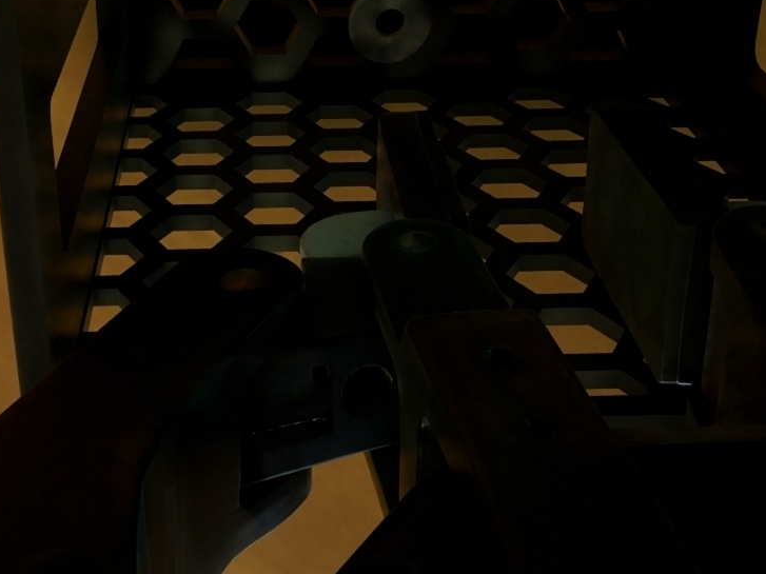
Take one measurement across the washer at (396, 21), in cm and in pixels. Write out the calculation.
Real span ≈ 1.9 cm
Endpoints: (349, 21), (431, 21)
Span in pixels = 431 − 349 = 82 px
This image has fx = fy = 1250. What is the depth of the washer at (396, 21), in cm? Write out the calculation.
Distance from the camera = focal length × real span ÷ span in pixels = 1250 × 1.9 ÷ 82 = 29.0 cm
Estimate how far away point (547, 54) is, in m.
0.286
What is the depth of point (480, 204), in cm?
23.3
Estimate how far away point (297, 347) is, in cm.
12.3
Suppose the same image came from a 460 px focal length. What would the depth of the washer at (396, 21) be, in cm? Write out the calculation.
Distance from the camera = focal length × real span ÷ span in pixels = 460 × 1.9 ÷ 82 = 10.7 cm
